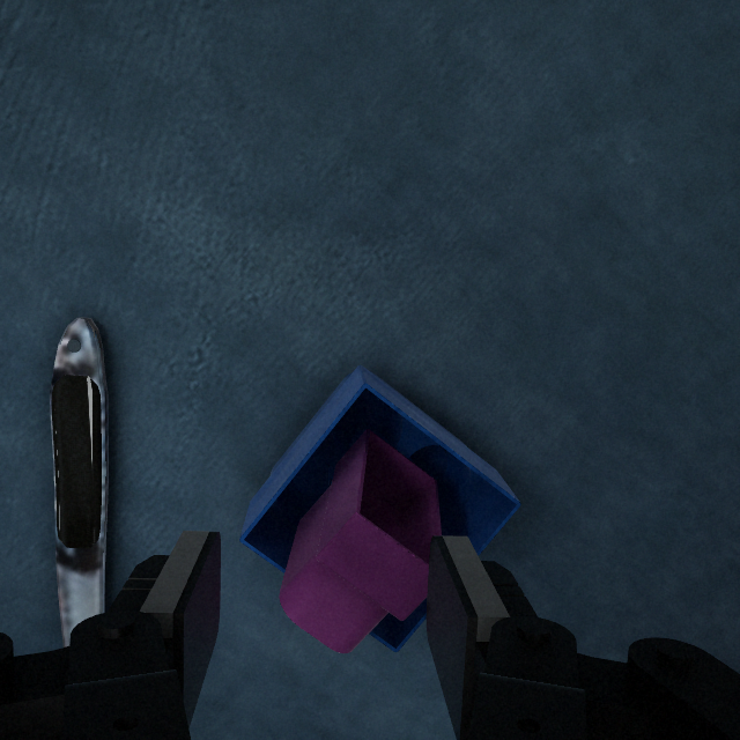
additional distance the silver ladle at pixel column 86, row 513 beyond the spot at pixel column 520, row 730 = 0.199 meters
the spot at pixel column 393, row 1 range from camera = 0.270 meters
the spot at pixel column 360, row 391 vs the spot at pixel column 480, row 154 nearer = the spot at pixel column 360, row 391
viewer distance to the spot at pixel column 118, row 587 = 0.298 meters
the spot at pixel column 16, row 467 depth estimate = 0.289 meters
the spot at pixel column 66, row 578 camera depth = 0.286 meters
